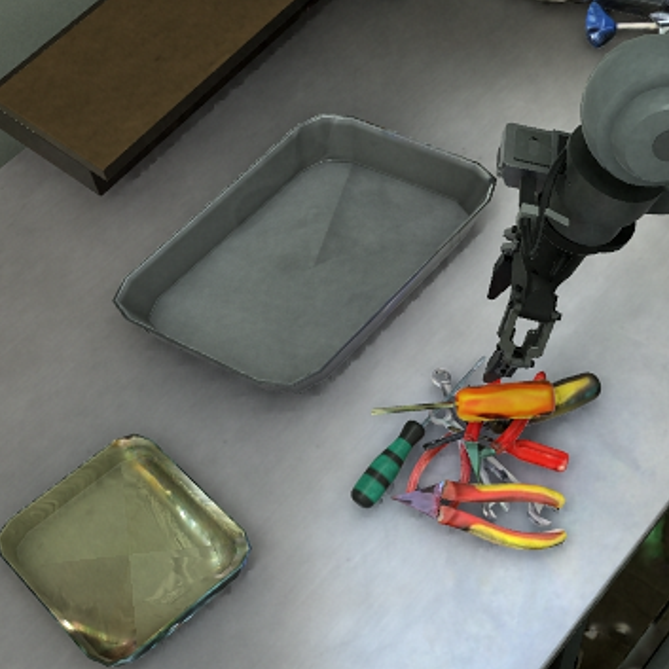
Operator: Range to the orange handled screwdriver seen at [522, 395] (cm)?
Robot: about 99.6 centimetres
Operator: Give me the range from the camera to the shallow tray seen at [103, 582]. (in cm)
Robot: about 102.1 centimetres
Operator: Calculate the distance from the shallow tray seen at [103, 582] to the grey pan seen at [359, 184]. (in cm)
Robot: about 52.9 centimetres
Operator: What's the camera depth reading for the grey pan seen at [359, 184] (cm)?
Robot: about 126.7 centimetres
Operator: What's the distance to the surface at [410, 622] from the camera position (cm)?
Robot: about 97.6 centimetres
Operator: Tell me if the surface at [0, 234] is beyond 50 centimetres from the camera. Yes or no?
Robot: yes
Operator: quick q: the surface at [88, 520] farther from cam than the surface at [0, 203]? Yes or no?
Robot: no
